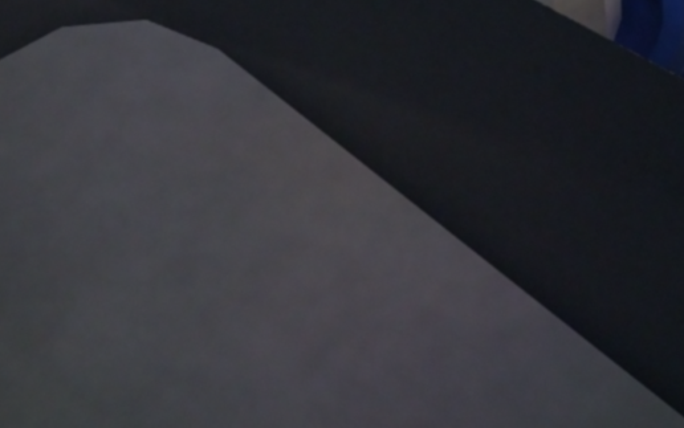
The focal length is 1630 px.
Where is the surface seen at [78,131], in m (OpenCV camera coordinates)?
(-0.033, -0.010, 0.203)

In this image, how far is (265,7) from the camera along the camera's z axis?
0.212 metres

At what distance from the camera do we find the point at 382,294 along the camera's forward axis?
0.184 m

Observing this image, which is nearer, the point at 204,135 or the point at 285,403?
the point at 285,403

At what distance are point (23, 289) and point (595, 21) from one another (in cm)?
15.2

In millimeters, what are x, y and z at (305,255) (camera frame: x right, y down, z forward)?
(-4, 5, 188)

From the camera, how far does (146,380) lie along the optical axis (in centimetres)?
18.3

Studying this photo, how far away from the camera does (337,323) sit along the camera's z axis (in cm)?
18.3

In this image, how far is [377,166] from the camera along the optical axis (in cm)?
19.7

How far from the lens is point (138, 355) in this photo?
185mm

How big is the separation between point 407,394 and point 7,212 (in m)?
0.056

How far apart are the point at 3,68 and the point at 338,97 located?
44 mm

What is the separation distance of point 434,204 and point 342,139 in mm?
15

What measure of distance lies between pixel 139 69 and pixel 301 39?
0.021 m

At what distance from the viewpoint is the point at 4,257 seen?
19.5cm

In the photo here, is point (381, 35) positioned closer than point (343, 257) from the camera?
No

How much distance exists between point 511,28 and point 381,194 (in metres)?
0.030

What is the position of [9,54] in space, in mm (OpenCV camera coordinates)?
(-43, -21, 211)

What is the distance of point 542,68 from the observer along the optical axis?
200 mm

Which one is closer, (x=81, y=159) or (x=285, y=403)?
(x=285, y=403)

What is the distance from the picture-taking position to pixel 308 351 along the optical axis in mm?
181
